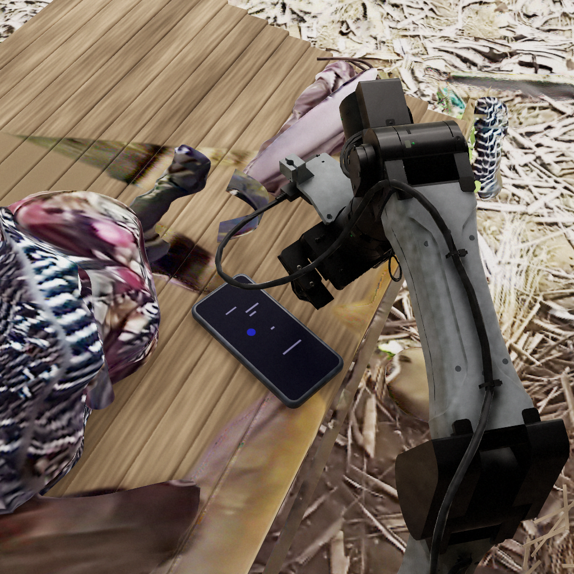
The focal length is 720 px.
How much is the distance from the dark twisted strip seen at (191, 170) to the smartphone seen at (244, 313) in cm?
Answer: Approximately 17.3 centimeters.
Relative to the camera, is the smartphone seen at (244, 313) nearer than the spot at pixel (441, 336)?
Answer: No.
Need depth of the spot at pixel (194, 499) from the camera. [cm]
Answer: Approximately 66.9 centimeters.
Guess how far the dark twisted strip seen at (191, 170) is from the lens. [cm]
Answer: Approximately 81.2 centimeters.
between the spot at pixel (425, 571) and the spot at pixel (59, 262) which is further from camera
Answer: The spot at pixel (59, 262).
